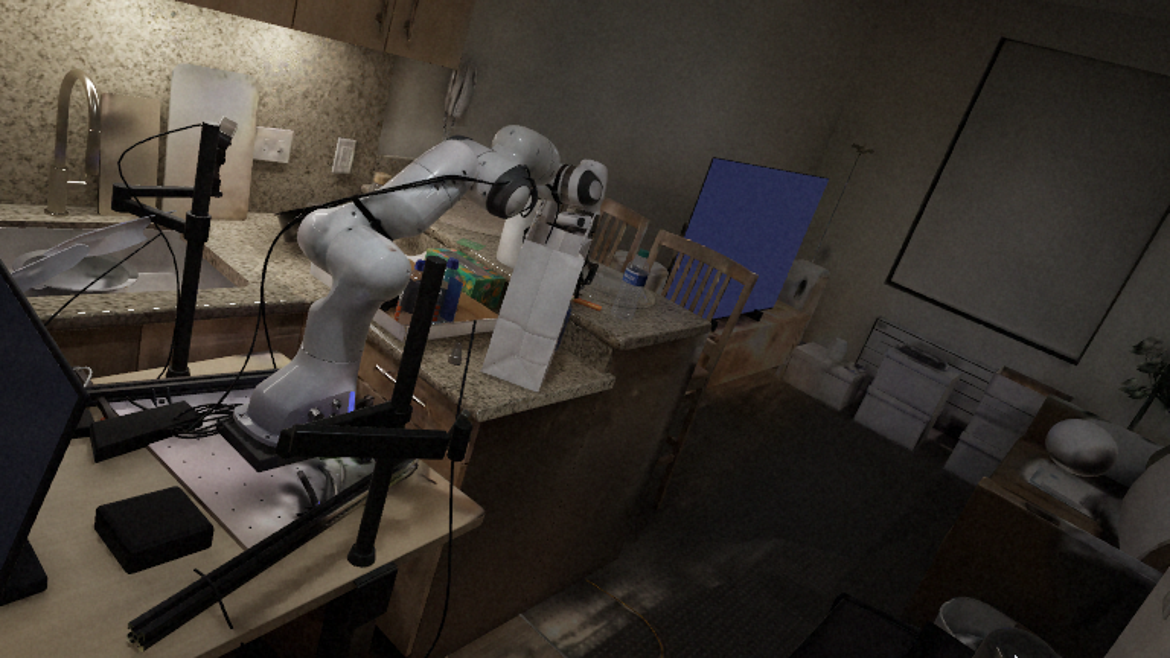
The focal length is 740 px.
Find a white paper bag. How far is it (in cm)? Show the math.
Location: (537, 329)
Edge pixels: (510, 382), (561, 230)
Span in pixels = sqrt((561 - 510)^2 + (382 - 230)^2) = 160 px
Actual span ≈ 40.2 cm
Distance = focal length * actual span / span in pixels = 740 * 40.2 / 160 = 185.9 cm
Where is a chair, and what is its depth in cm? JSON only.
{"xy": [712, 256], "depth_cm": 288.3}
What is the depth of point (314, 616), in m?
2.036
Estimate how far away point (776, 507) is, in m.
3.399
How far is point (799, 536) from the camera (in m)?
3.227
